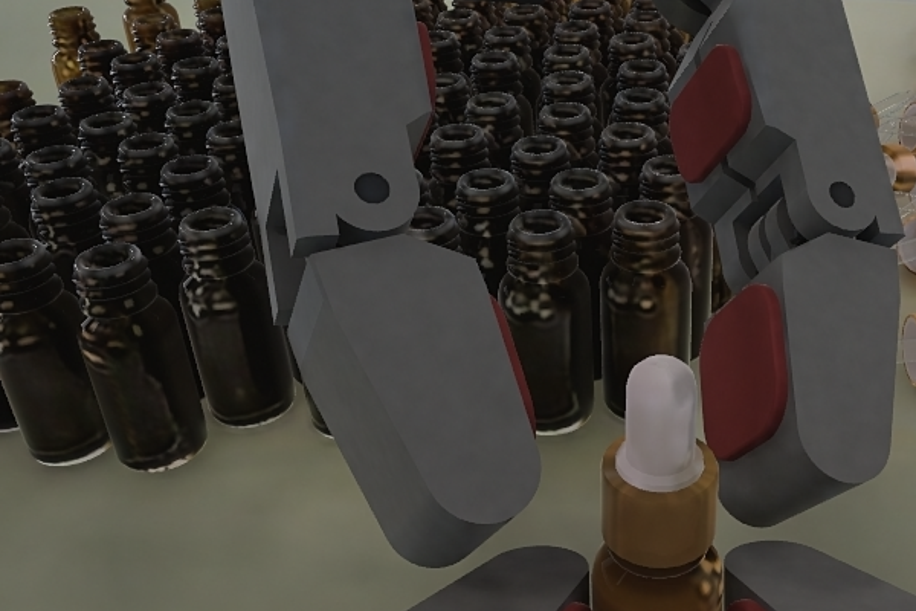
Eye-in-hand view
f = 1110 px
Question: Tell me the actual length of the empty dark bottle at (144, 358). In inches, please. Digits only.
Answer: 2.4

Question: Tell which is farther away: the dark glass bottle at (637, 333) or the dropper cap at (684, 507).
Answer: dark glass bottle

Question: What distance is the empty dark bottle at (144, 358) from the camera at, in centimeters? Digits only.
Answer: 26.8

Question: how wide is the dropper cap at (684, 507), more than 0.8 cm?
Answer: Yes.

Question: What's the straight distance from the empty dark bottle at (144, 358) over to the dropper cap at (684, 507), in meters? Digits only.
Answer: 0.154

